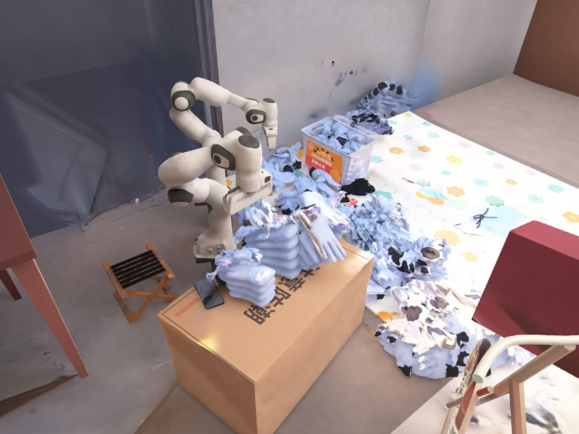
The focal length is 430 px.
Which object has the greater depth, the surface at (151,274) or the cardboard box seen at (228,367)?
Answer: the surface at (151,274)
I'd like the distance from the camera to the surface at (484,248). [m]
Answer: about 2.61 m
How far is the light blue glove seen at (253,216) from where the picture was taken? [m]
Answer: about 1.49 m
